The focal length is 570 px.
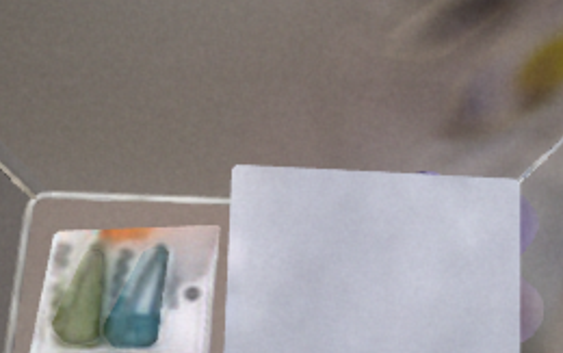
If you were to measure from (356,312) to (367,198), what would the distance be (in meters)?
0.030

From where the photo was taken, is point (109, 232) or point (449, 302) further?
point (109, 232)

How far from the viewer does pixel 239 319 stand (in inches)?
5.67

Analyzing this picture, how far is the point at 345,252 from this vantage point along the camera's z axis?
0.477ft

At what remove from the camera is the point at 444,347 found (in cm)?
13.7

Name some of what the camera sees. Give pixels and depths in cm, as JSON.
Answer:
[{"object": "hair clip card", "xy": [141, 273], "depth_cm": 25.1}]

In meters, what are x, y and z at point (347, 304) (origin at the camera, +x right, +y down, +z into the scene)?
(0.017, 0.033, 0.142)

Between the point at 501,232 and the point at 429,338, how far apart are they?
33mm

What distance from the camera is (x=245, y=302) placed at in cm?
14.5

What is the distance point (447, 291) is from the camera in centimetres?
14.0

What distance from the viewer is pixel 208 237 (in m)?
0.259

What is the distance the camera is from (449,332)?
13.8 centimetres

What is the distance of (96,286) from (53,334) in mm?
25

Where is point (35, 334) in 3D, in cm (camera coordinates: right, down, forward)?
(-9.9, 6.5, 24.4)

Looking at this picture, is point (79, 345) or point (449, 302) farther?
point (79, 345)

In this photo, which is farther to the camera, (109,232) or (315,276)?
(109,232)

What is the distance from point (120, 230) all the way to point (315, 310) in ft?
0.458

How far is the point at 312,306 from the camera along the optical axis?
143 mm
